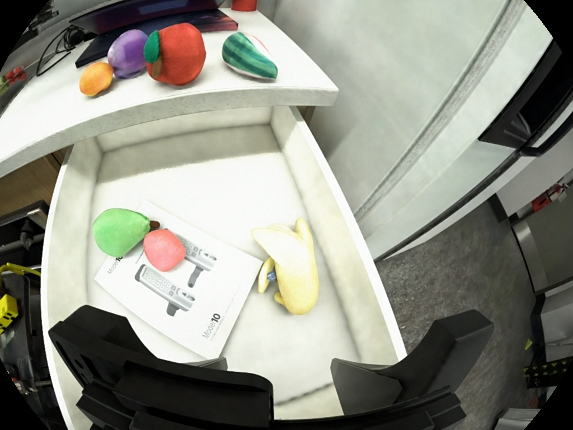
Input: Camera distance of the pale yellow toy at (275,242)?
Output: 25.8 cm
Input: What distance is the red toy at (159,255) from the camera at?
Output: 22.6 cm
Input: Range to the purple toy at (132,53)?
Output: 17.9 cm
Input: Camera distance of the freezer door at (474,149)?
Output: 19.5 cm
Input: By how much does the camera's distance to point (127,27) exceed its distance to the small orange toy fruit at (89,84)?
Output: 13.6 cm
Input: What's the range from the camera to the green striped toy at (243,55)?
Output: 21.0 cm
